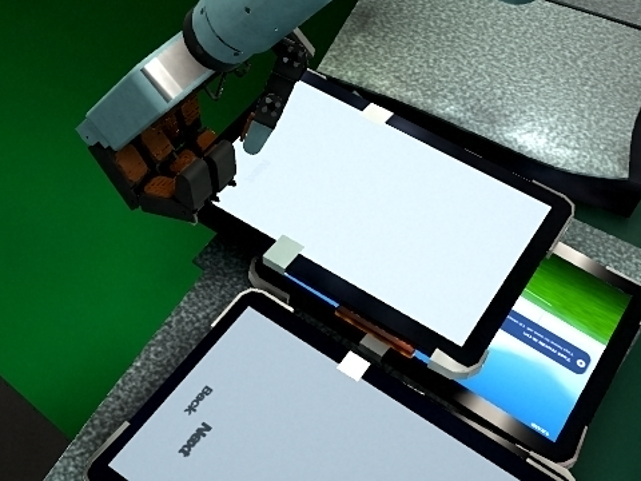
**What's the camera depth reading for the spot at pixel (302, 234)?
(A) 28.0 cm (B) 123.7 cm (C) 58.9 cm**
C

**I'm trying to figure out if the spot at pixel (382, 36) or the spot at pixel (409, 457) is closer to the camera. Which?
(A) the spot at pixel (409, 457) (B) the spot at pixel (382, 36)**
A

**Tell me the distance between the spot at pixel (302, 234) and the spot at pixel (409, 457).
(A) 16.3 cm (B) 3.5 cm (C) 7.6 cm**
A

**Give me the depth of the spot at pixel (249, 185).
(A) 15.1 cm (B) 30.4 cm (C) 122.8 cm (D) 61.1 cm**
D

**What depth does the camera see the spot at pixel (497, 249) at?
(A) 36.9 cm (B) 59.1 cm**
B

